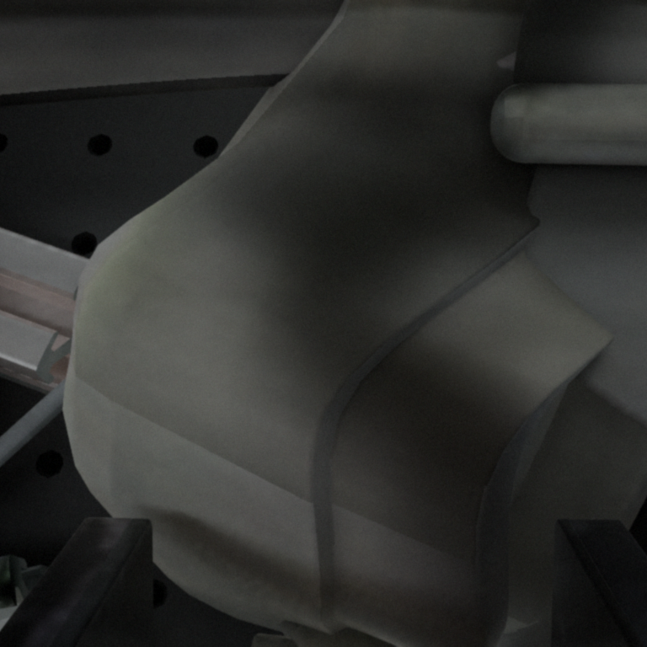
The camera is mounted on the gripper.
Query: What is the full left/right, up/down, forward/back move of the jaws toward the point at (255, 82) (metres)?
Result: 0.012 left / 0.059 up / 0.027 forward
